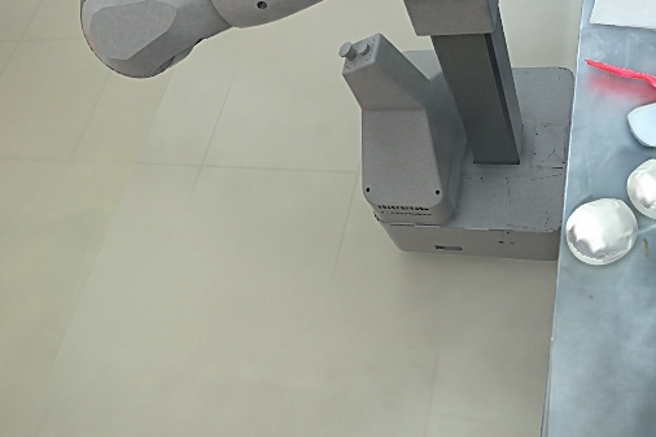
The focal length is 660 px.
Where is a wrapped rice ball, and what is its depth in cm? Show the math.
Position in the image: (599, 231)
Edge pixels: (568, 243), (636, 220)
Size in the image = sqrt((636 - 568)^2 + (243 - 220)^2) = 72 px
Actual size ≈ 9.7 cm
Distance = focal length * actual size / size in the image = 660 * 9.7 / 72 = 88.9 cm
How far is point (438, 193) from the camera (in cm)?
162.4
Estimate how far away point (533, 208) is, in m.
1.650
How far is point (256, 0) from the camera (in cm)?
69.0
